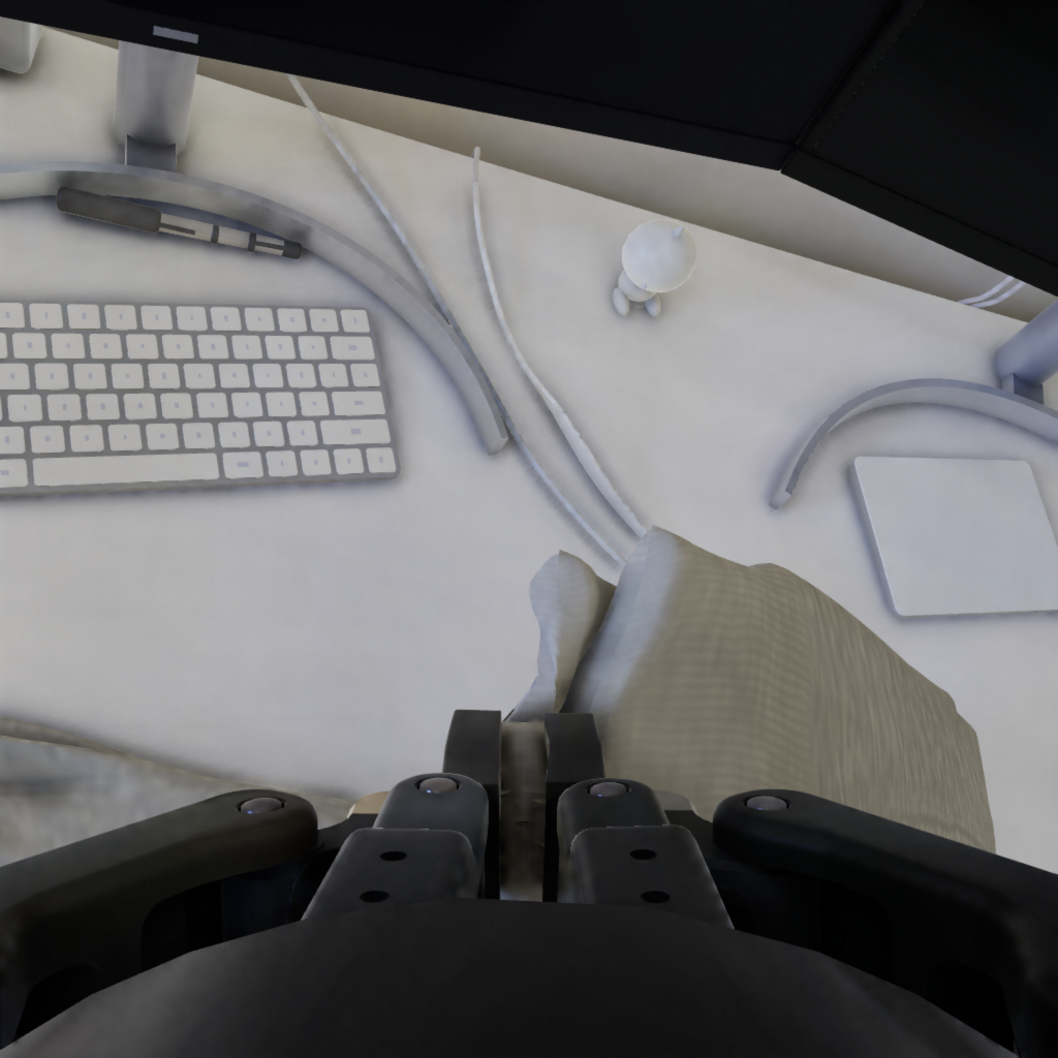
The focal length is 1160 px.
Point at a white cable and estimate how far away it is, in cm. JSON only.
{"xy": [630, 519], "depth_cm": 70.8}
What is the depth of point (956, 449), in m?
0.849
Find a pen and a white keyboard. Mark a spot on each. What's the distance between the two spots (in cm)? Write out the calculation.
Pen: at (208, 232), depth ≈ 68.7 cm
White keyboard: at (138, 395), depth ≈ 62.5 cm
Gap in the image plane ≈ 10.5 cm
Depth gap = 68.7 − 62.5 = 6.2 cm
Straight-line distance = √(gap in the image plane² + depth gap²) = √(10.5² + 6.2²) = 12.2 cm
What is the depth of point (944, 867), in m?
0.112
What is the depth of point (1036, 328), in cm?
86.3
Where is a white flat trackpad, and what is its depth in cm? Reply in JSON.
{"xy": [989, 512], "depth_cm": 81.9}
